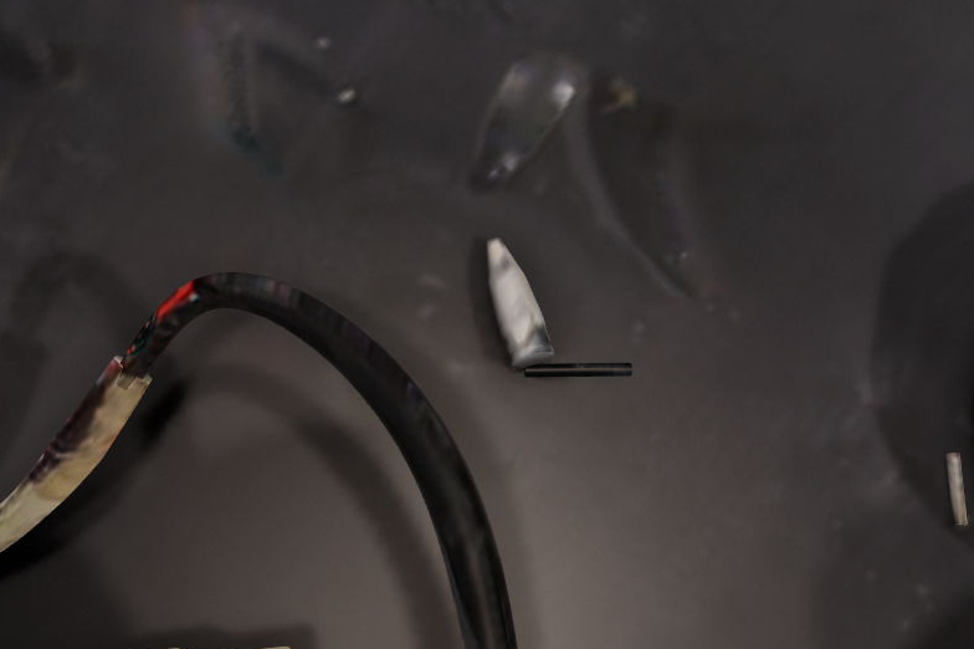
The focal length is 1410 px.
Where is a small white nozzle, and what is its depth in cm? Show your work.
Pixel: (505, 281)
Edges: (493, 238), (534, 364)
Size in the image = √((534 - 493)² + (364 - 238)²) = 133 px
True size ≈ 2.2 cm
Distance = focal length · true size / size in the image = 1410 · 2.2 / 133 = 23.3 cm
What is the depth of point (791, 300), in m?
0.227
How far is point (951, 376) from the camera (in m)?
0.224
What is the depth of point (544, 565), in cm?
21.8
